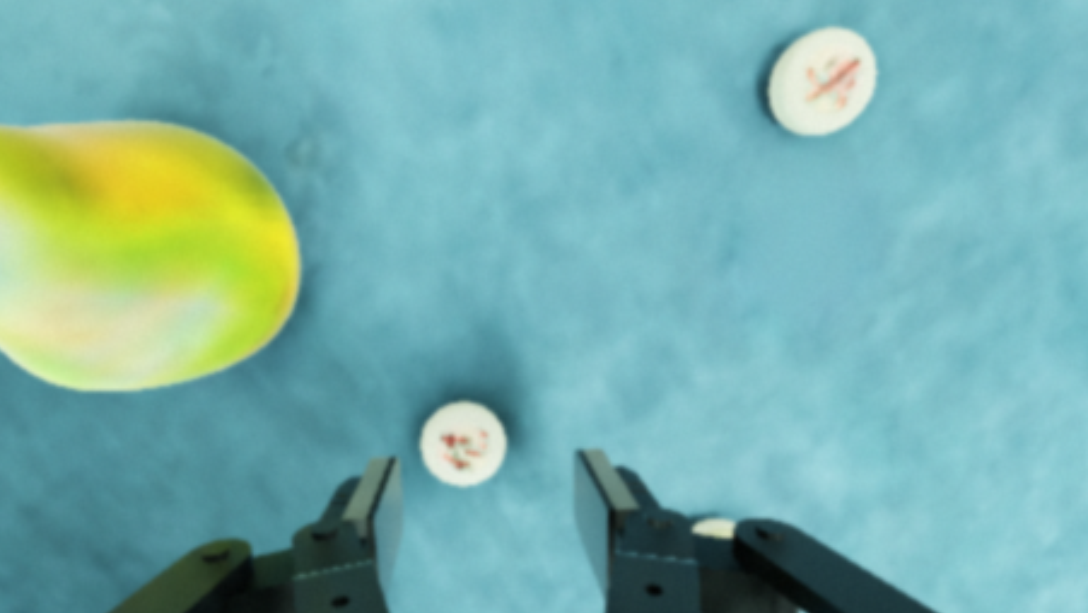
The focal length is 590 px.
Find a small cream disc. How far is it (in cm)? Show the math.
Pixel: (474, 440)
Opposite edges: (422, 444), (506, 444)
Apparent size = 506 − 422 = 84 px
True size ≈ 2.6 cm
Distance = focal length × true size ÷ apparent size = 590 × 2.6 ÷ 84 = 18.3 cm
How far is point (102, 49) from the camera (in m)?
0.162
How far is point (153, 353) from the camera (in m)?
0.134
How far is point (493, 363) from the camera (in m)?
0.184
